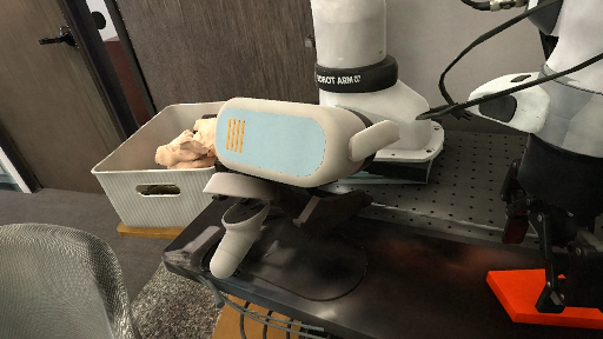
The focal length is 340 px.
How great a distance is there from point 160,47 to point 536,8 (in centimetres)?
132.1

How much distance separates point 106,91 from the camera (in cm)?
163.4

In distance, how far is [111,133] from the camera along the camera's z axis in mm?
1859

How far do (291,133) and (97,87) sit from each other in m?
1.664

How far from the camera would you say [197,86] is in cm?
132.3

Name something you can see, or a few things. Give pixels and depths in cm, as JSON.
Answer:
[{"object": "hand controller", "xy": [238, 231], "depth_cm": 42.5}, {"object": "headset", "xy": [322, 131], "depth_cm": 31.5}]

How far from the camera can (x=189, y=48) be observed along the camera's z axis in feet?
4.076

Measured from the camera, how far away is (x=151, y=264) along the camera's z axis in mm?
1631

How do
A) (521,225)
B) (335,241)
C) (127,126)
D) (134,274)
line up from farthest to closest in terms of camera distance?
1. (127,126)
2. (134,274)
3. (335,241)
4. (521,225)

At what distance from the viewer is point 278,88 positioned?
3.930 ft

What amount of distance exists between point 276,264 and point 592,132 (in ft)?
1.167

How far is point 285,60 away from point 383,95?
0.674m

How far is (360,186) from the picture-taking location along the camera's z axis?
0.570 m

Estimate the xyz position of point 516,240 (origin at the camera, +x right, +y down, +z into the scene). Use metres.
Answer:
(0.250, 0.083, 0.399)

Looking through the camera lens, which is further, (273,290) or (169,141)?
(169,141)

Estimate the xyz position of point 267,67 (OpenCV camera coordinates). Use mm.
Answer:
(-114, -346, 1168)

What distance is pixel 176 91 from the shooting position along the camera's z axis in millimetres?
1376

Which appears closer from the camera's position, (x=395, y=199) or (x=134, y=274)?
(x=395, y=199)
